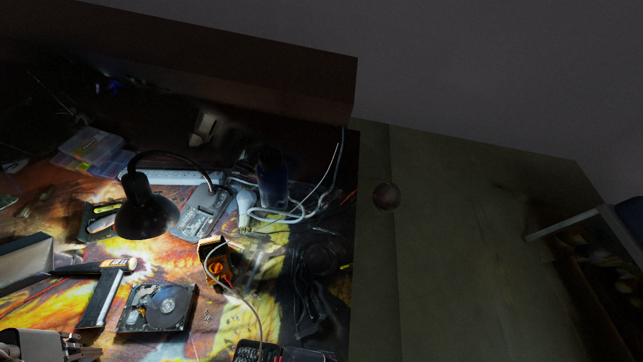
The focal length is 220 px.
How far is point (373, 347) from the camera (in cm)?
116.2
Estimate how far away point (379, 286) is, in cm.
133.8
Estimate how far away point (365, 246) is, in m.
1.47
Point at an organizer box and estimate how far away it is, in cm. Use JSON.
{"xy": [100, 149], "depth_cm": 71.9}
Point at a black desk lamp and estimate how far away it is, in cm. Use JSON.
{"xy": [155, 215], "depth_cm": 49.2}
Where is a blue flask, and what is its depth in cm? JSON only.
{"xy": [275, 197], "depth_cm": 63.6}
